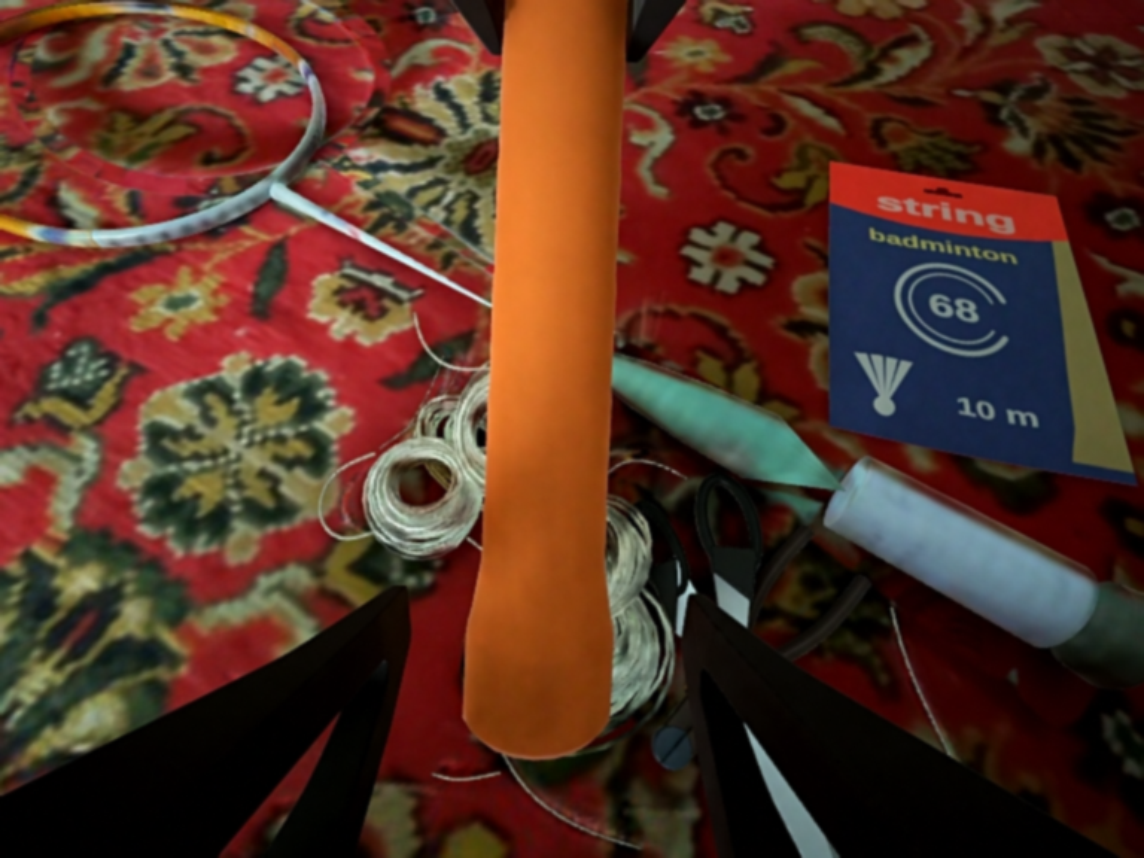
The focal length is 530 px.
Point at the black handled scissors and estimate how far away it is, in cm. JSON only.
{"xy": [730, 587], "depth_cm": 19.3}
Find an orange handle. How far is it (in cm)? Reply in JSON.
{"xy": [531, 474], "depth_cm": 9.2}
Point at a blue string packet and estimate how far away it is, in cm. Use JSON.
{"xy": [1000, 343], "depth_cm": 25.2}
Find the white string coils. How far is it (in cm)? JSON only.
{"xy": [468, 505], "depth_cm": 19.4}
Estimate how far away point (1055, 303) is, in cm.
26.5
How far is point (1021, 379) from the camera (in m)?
0.24
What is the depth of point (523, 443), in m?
0.09
